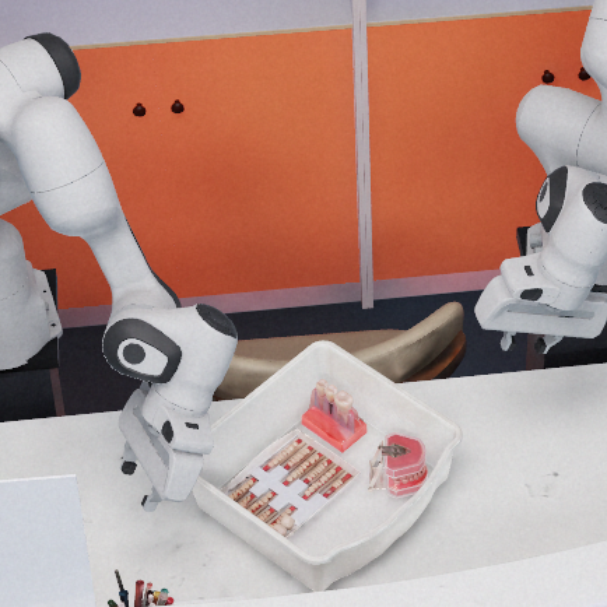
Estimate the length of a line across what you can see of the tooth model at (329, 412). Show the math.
Physical span ≈ 10.0 cm
Opposite edges: (310, 399), (363, 435)
Apparent span = √((363 - 310)² + (435 - 399)²) = 64 px
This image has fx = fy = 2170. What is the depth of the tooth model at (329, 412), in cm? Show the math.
Distance from the camera = focal length · physical span / apparent span = 2170 · 10.0 / 64 = 339.1 cm
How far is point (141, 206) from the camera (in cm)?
435.8
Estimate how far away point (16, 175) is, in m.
3.219
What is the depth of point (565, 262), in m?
3.045
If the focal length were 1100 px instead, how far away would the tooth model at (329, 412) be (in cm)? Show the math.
Distance from the camera = focal length · physical span / apparent span = 1100 · 10.0 / 64 = 171.9 cm
